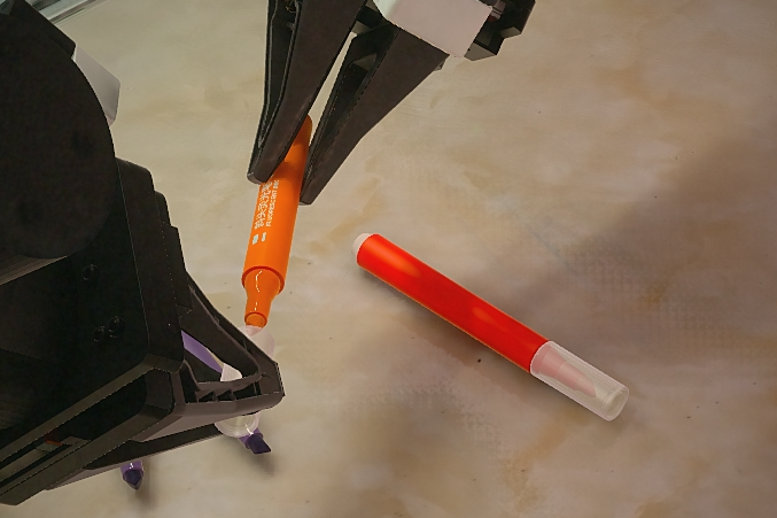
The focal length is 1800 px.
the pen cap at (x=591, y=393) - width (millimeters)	15
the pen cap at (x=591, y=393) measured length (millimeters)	39
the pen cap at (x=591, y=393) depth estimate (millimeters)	679
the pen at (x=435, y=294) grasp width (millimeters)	15
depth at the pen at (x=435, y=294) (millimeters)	719
